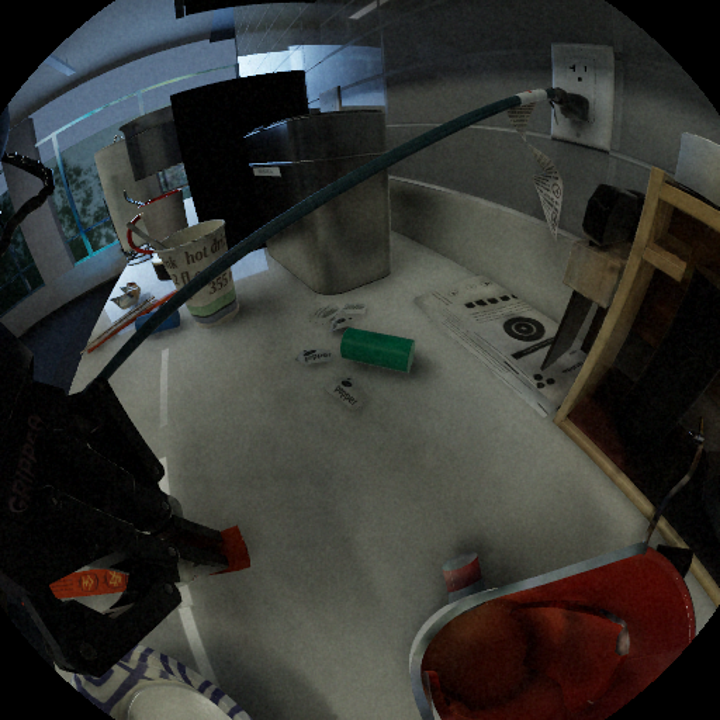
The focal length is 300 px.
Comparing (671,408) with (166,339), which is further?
(166,339)

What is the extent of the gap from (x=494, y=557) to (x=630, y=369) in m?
0.236

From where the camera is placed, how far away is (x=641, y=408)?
5.90 inches

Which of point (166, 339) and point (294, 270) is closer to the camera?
point (166, 339)

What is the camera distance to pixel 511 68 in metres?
0.190

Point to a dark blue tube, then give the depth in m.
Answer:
(204, 277), 0.152 m

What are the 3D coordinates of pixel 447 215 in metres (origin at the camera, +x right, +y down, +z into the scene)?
(0.128, -0.210, 0.389)

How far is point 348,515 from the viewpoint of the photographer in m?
0.173

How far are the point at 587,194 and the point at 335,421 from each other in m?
0.329

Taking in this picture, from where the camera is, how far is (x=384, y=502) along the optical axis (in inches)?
6.99

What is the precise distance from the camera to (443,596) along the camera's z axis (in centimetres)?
12.9

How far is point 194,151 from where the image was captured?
353 mm

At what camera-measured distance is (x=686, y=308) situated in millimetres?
104

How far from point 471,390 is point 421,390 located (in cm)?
4.4

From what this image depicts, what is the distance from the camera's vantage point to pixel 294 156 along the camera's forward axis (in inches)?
10.10

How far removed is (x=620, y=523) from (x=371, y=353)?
24.5cm

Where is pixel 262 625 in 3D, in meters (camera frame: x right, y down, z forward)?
(-0.057, 0.154, 0.119)

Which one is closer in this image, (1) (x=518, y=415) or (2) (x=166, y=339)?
(1) (x=518, y=415)
